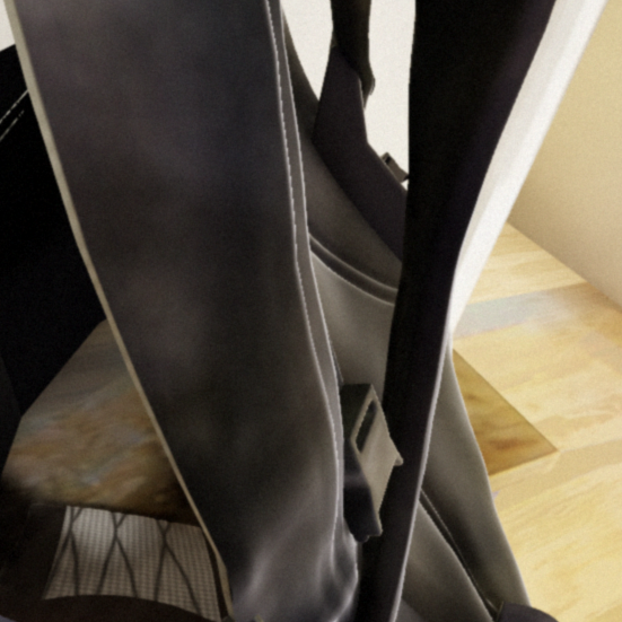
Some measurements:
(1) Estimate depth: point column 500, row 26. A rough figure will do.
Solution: approx. 0.17 metres
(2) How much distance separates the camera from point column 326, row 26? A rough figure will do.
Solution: approx. 0.64 metres
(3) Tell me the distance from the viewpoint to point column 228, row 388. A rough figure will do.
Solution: approx. 0.11 metres
